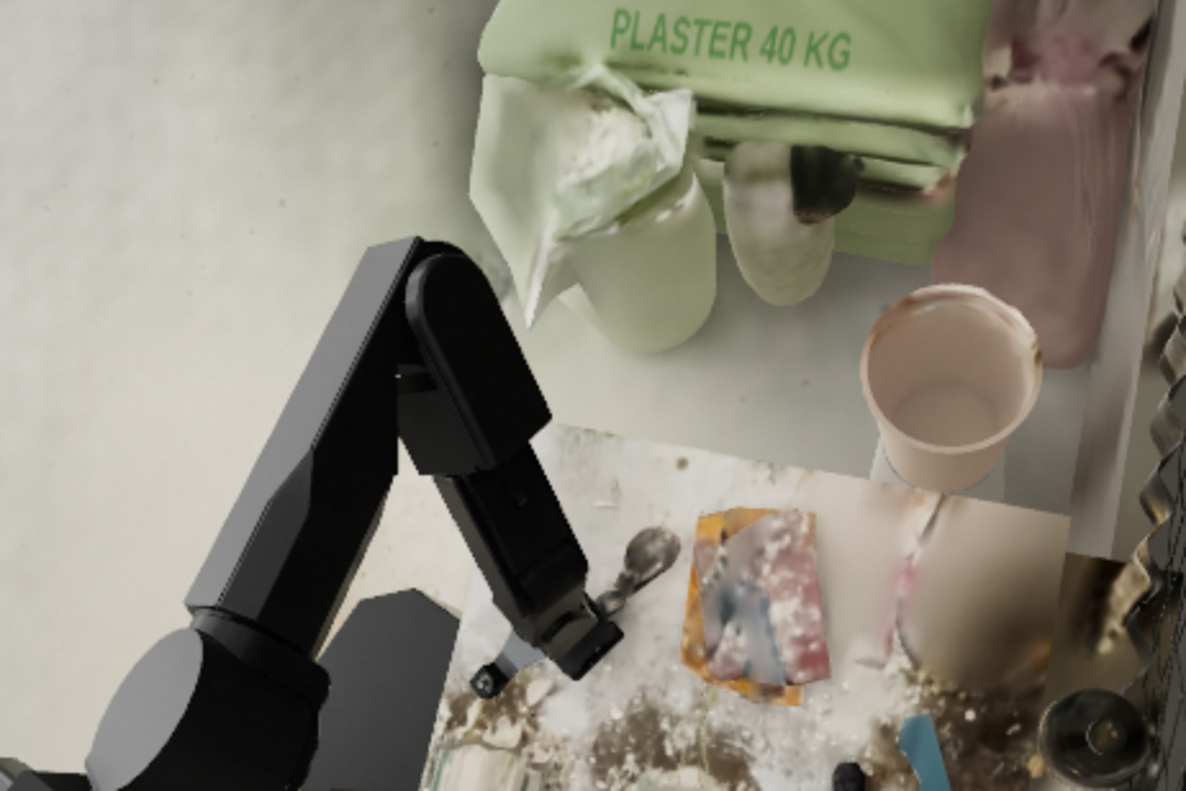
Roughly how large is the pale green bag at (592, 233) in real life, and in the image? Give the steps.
Real size ≈ 36.4 cm
Edge pixels: (584, 320), (606, 90)
Size in pixels = √((606 - 584)² + (320 - 90)²) = 231 px
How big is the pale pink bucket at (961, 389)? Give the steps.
Real size ≈ 20.9 cm
Edge pixels: (870, 332), (1013, 429)
Size in pixels = √((1013 - 870)² + (429 - 332)²) = 173 px
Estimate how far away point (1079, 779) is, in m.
1.214
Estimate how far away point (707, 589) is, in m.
1.398
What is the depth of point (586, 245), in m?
1.898
